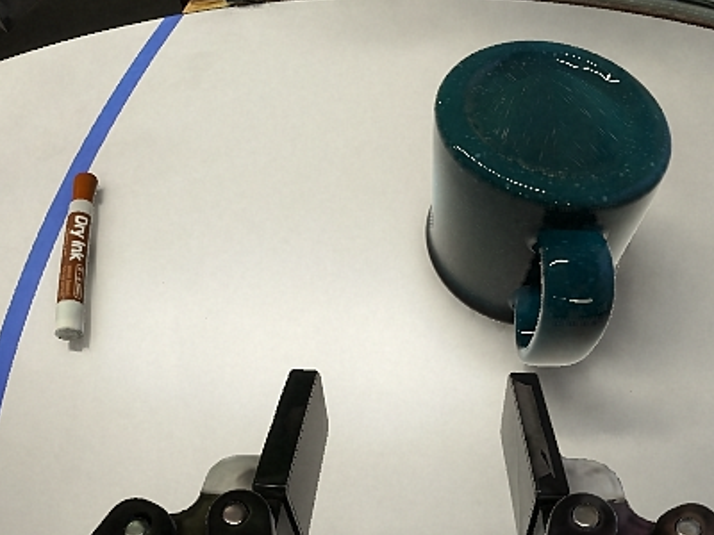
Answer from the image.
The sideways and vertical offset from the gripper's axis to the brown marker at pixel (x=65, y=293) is 20.1 centimetres to the left and 3.0 centimetres down.
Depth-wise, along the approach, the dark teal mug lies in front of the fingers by 6.9 centimetres.
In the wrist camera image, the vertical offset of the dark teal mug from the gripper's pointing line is 4.1 centimetres up.
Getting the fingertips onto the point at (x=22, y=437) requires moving 22.8 centimetres to the left, 9.1 centimetres down and 4.2 centimetres forward.
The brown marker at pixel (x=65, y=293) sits 22.7 centimetres from the gripper's fingertips.
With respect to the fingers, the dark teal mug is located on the right.
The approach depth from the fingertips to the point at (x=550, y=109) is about 9.3 centimetres.
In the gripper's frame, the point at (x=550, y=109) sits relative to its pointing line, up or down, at 5.7 centimetres up.
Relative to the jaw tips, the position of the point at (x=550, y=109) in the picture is higher.
